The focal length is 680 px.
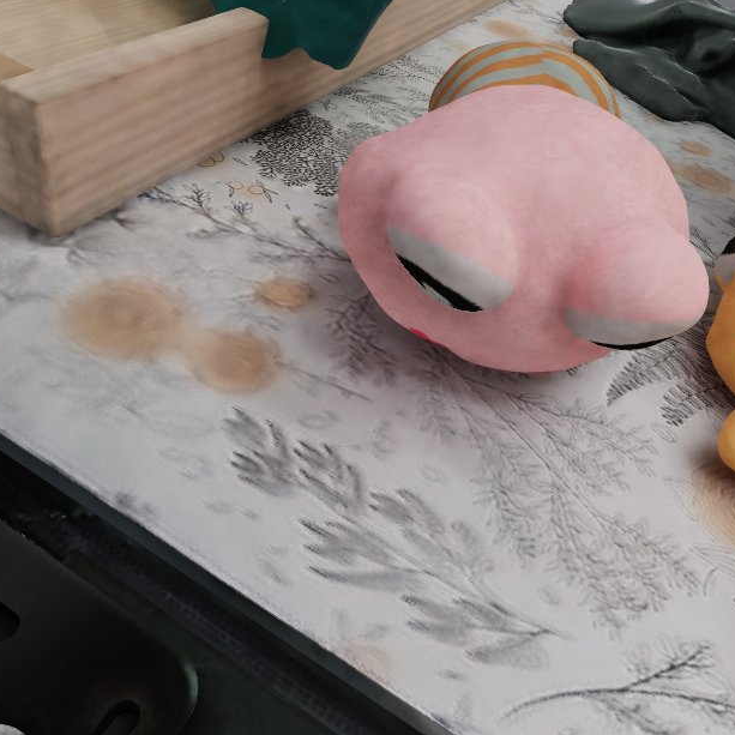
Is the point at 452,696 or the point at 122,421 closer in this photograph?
the point at 452,696

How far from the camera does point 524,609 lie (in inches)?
7.19

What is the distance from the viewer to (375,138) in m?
0.272

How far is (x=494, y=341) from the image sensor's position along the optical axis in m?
0.196

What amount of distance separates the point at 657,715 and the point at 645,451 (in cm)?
8.6

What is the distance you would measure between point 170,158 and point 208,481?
151 mm

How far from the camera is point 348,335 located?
0.797ft

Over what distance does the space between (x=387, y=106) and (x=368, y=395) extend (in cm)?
21.7

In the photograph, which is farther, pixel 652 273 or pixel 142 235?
pixel 142 235

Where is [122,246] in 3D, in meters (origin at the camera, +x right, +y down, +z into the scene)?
(-0.091, -0.045, 0.254)

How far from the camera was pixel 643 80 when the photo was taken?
1.461ft

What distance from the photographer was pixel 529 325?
0.188m

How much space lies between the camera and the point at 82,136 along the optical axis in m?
0.233

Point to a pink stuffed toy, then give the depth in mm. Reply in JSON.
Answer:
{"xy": [507, 172], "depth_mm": 179}

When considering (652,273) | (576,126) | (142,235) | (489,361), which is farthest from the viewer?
(142,235)

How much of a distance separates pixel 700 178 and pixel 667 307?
0.271 meters

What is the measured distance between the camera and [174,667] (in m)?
0.136

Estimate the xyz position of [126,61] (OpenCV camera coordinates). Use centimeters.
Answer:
(-8.5, -10.8, 23.9)
